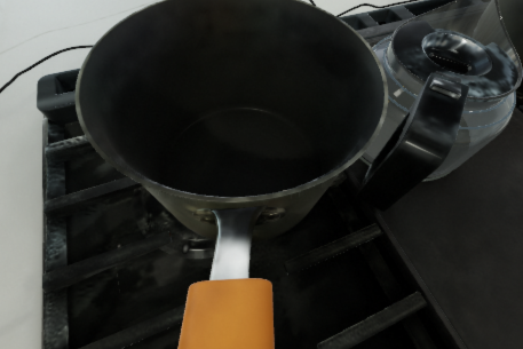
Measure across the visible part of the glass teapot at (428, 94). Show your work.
Actual size ~ 11.6 cm
Endpoints: (392, 33), (467, 159)
Size in the image = sqrt((467 - 392)**2 + (159 - 33)**2) = 147 px
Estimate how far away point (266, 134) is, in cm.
26.6
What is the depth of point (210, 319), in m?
0.073
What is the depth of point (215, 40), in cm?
22.0
